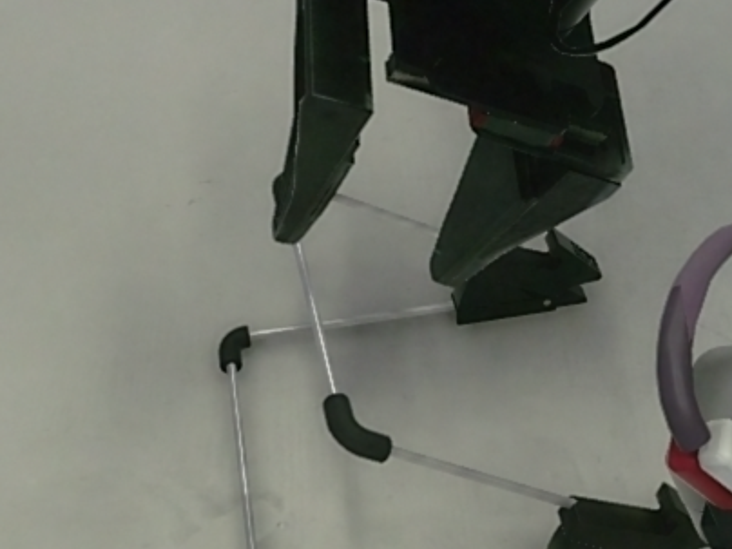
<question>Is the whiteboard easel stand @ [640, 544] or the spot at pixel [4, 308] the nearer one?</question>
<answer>whiteboard easel stand @ [640, 544]</answer>
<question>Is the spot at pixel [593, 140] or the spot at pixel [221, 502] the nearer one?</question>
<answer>spot at pixel [593, 140]</answer>
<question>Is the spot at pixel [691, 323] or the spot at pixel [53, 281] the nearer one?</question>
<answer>spot at pixel [691, 323]</answer>
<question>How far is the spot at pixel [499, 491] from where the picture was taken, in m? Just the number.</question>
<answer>0.686</answer>
